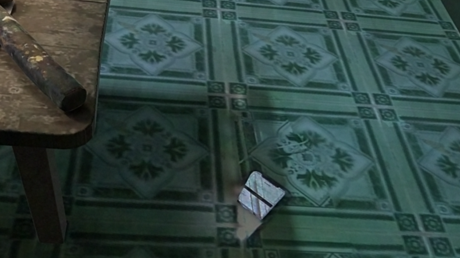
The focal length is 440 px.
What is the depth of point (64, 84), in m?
0.42
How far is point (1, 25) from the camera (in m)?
0.47
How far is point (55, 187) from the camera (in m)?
0.60
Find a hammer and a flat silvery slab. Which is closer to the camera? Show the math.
Hammer: pixel (46, 66), depth ≈ 43.4 cm
Flat silvery slab: pixel (257, 190), depth ≈ 81.0 cm
Comparison: 43.4 < 81.0
Closer to the camera: hammer
